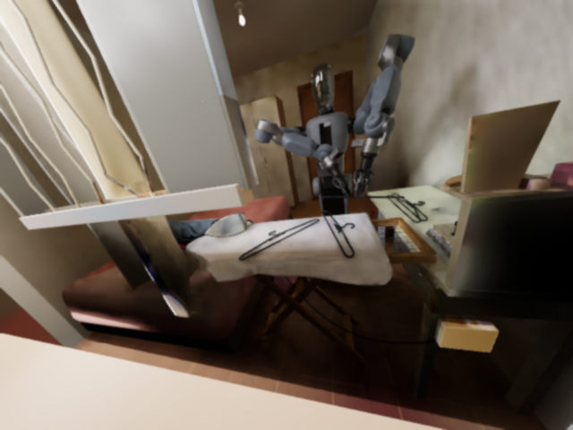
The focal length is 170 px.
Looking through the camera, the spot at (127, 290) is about 103.9 centimetres away.
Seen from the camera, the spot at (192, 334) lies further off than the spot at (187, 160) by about 52.6 centimetres.
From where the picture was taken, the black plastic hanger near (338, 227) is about 74.3 centimetres away.
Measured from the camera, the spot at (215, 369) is 102.4 centimetres away.
